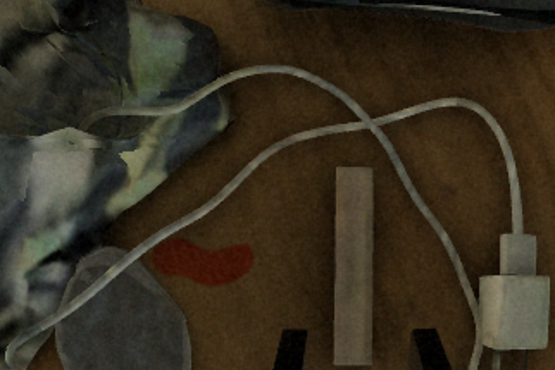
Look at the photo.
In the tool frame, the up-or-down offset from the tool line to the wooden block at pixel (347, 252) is 0.6 inches up.
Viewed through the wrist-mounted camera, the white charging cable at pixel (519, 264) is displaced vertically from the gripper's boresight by 0.3 inches up.
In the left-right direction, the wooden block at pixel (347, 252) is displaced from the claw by 0.1 inches to the left.
